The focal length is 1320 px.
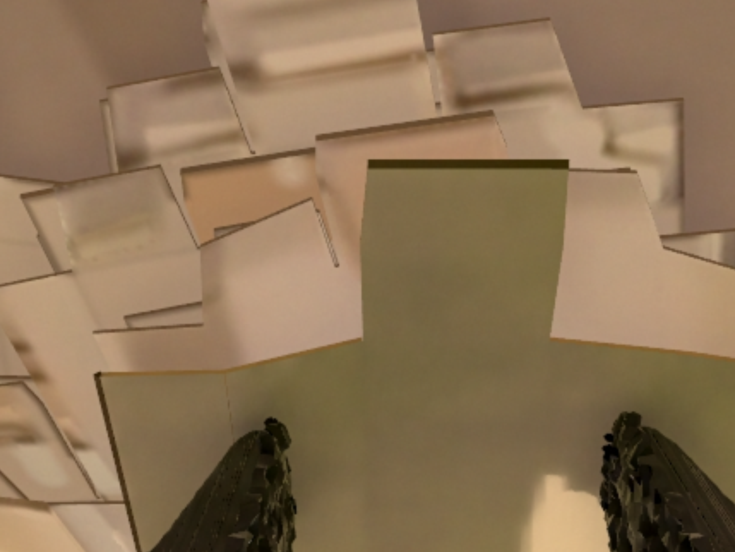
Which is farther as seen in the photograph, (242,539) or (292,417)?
(292,417)

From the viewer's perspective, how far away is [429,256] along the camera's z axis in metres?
0.13

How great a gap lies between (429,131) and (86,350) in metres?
0.06

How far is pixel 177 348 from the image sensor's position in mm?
151

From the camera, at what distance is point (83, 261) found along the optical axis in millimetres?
153

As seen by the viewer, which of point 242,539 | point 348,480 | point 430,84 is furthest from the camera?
point 348,480

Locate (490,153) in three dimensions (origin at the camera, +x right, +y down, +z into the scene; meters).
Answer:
(0.013, -0.013, 0.137)

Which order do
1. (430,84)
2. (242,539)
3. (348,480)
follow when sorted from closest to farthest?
(242,539), (430,84), (348,480)

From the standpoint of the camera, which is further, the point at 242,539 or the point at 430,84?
the point at 430,84

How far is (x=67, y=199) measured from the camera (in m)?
0.15

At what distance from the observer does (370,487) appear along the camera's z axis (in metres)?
0.16

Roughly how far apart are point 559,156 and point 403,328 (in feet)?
0.09

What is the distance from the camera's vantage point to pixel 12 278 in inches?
6.77

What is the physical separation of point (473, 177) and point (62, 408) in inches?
3.02

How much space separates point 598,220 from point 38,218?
0.208 ft

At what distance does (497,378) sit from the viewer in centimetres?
14.8

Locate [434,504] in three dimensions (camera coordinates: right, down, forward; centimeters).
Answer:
(0.8, 2.9, 16.5)

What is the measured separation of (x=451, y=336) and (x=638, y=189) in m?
0.03

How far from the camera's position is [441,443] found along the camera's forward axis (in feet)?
0.51

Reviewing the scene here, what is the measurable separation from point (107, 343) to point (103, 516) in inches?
1.71

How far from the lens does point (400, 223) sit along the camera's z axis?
0.422 ft

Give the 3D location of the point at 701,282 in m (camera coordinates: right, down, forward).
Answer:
(0.037, 0.001, 0.144)
